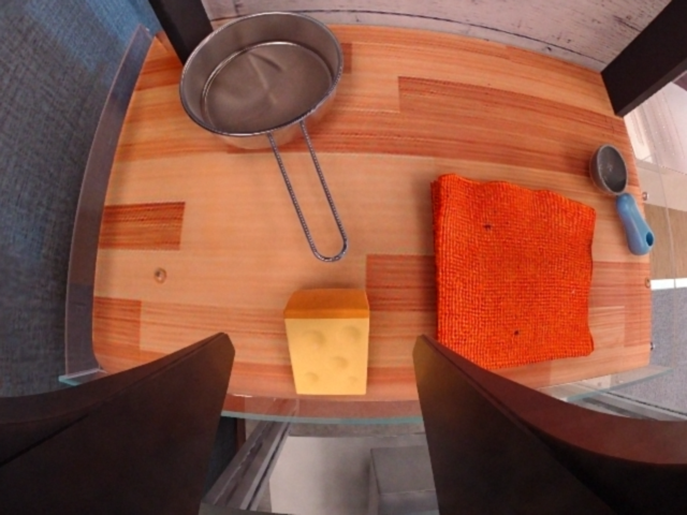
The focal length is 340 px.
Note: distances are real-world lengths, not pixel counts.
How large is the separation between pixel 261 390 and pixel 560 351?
0.18 metres

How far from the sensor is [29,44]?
0.421 ft

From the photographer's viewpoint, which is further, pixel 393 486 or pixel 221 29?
pixel 393 486

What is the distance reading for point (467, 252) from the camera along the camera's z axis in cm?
17.6

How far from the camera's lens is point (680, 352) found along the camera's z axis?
2.320ft

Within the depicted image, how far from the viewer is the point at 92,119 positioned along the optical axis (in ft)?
0.74

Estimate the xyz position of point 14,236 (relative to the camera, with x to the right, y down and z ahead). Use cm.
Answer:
(-22.9, -1.5, 15.3)

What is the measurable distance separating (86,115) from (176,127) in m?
0.12

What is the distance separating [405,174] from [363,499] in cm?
57.5

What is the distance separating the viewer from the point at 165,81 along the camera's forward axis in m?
0.20

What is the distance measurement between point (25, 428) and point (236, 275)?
15.7cm

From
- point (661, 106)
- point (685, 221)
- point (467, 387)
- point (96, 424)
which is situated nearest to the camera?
point (96, 424)

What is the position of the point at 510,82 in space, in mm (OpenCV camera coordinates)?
(121, -128, 200)

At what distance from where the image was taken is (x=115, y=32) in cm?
22.2

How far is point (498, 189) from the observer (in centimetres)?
17.9

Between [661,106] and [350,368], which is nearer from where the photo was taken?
[350,368]

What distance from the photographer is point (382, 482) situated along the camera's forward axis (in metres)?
0.39

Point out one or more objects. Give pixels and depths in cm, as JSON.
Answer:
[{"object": "silver metal container", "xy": [225, 82], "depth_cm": 19.7}, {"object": "yellow cheese wedge", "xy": [333, 319], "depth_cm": 14.6}, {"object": "orange cloth", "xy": [507, 315], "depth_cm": 17.2}, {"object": "scoop", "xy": [603, 174], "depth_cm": 18.9}]
